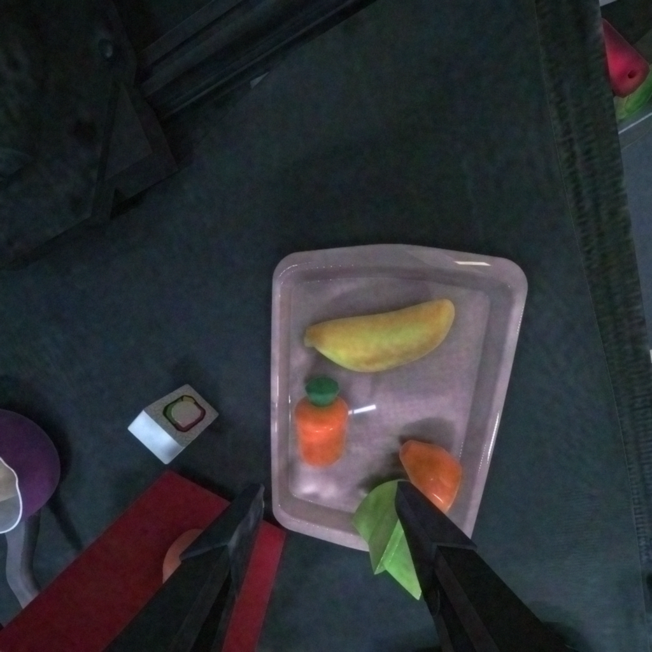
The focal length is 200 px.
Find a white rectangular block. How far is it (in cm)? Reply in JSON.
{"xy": [171, 426], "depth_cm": 13.5}
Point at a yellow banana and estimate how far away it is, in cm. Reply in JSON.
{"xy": [331, 339], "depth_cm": 11.3}
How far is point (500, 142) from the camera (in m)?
0.111
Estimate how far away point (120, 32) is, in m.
0.099
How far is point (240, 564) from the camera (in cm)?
6.9
